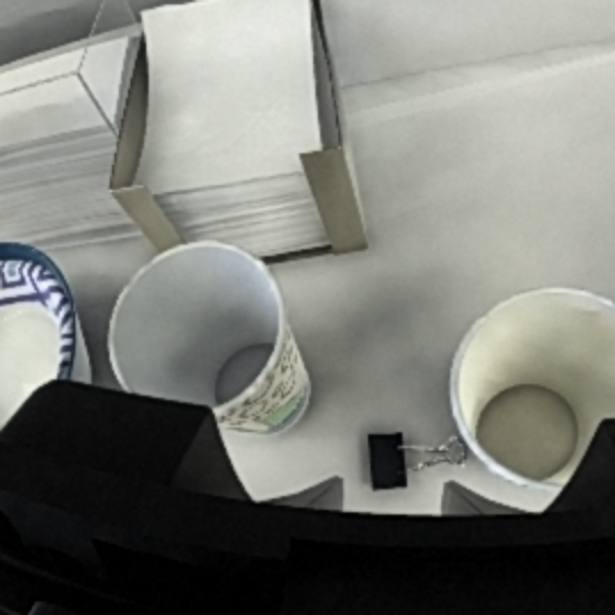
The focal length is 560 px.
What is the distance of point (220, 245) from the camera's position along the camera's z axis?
0.881 feet

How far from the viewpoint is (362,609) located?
0.035 metres

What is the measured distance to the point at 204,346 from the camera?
1.107 ft

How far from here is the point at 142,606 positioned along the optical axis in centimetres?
4.1

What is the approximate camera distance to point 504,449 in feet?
0.982

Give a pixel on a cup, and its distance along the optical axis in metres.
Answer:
[590,350], 0.247 metres

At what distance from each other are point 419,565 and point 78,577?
27mm

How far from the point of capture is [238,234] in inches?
14.18

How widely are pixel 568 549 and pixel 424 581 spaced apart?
1.1 centimetres

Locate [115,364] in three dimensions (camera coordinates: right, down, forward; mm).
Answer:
(-89, 30, 253)

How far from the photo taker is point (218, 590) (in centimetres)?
4.5

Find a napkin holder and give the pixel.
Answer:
(341, 188)

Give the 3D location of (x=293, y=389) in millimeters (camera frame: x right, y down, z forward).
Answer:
(-8, 44, 298)

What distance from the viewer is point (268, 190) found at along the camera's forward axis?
320mm

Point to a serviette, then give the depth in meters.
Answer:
[245,133], 0.332 meters

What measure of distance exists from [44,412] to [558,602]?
4.6 centimetres
